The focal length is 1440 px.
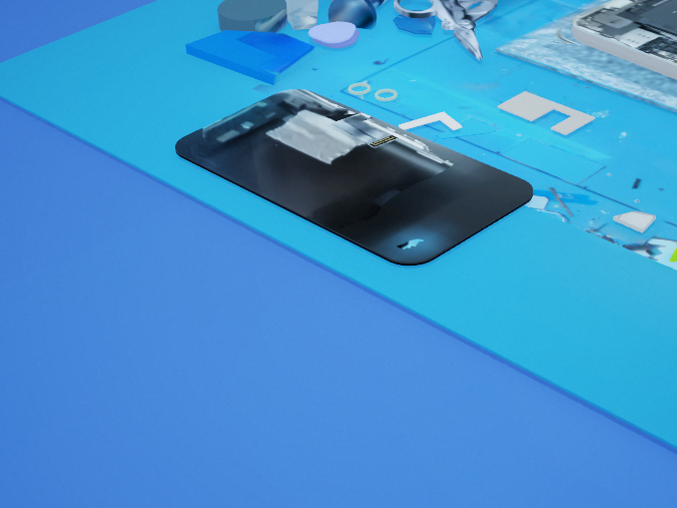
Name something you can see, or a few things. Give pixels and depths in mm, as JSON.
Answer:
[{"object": "silver screwdriver", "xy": [363, 14], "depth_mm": 698}, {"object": "round grey container", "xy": [257, 6], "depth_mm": 707}, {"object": "bubble wrap sheet", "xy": [539, 51], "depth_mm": 661}, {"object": "blue opening pick", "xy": [406, 23], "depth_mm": 697}, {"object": "blue plastic box", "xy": [252, 58], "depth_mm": 671}, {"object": "black phone screen", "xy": [429, 211], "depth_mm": 548}]

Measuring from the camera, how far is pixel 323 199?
561 mm

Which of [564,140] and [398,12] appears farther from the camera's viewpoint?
[398,12]

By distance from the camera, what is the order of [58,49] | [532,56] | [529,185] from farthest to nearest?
[58,49] > [532,56] > [529,185]

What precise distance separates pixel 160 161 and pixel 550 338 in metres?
0.201

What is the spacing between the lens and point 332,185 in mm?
569

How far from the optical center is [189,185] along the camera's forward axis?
583mm

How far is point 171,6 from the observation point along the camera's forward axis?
74.2 cm

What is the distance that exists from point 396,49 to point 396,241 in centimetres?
17.4

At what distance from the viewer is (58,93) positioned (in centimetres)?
66.4

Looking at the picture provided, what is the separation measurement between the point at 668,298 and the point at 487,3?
261 mm

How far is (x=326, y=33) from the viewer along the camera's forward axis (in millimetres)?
687

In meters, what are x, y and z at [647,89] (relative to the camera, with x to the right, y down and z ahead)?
(0.134, -0.071, 0.621)

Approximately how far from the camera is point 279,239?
0.543 metres

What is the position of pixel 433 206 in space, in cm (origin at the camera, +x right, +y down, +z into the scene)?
(3.6, -1.8, 55.1)

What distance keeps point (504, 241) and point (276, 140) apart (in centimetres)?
12.1

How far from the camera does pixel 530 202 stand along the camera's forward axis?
55.4 centimetres

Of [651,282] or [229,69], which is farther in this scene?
[229,69]
